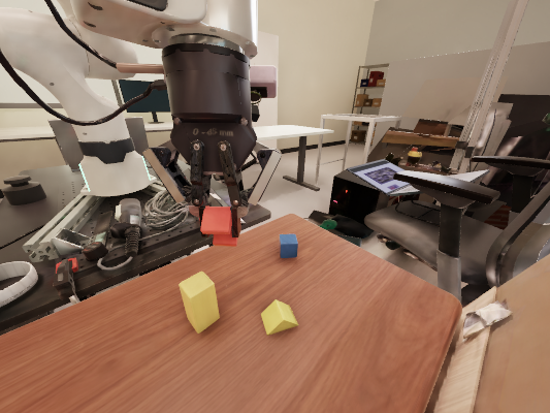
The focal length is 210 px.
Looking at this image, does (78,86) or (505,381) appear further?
(78,86)

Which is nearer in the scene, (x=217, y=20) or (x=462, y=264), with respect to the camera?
(x=217, y=20)

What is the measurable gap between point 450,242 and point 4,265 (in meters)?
1.010

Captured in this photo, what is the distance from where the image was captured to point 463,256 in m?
0.704

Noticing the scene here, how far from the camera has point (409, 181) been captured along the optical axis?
627 mm

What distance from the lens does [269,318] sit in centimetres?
25.4

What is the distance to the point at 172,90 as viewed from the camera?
0.563 ft

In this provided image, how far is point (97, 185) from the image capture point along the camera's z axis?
562mm

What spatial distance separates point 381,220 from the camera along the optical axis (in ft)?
3.025

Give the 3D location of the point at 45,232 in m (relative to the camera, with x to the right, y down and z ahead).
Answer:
(-0.456, 0.052, 0.420)

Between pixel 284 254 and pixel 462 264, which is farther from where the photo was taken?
pixel 462 264

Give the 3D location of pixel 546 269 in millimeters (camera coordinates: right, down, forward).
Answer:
(297, 69, 226)

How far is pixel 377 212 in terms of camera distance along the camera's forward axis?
1.011 m

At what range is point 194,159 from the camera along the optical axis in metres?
0.202

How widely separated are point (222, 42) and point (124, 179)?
21.93 inches

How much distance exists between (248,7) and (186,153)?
0.422 ft

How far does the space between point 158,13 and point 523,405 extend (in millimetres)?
345
